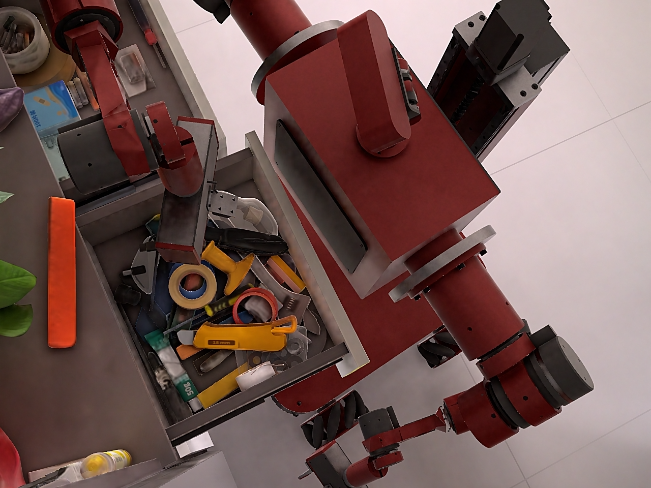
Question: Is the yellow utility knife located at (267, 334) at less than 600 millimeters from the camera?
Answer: no

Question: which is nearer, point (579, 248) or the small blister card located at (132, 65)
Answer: The small blister card located at (132, 65) is closest.

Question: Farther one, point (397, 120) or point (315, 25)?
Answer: point (315, 25)

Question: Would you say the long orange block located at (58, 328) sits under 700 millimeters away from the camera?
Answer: no

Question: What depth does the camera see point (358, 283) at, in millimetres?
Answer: It's about 1119 millimeters away.

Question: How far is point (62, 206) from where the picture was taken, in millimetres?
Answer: That's 986 millimeters.

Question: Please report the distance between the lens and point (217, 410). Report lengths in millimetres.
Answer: 995 millimeters, roughly.

